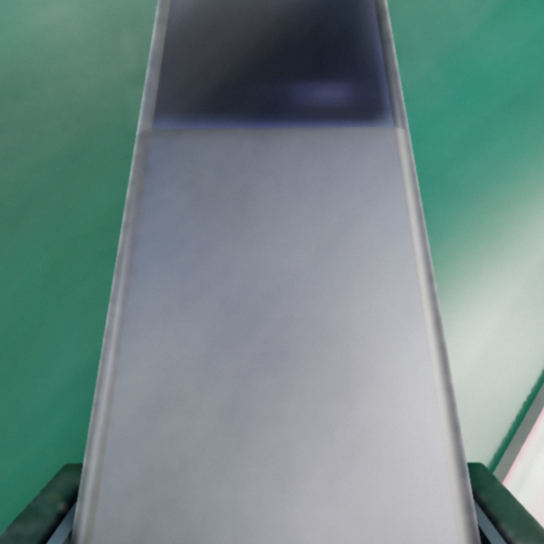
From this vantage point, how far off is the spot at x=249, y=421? 7 centimetres
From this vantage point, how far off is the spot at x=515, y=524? 7 centimetres
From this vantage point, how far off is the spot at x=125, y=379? 7 centimetres
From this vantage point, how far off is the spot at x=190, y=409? 7 centimetres
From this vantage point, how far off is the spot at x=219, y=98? 10 centimetres
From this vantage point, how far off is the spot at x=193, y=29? 11 centimetres
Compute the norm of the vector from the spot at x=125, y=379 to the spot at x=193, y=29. 8 centimetres
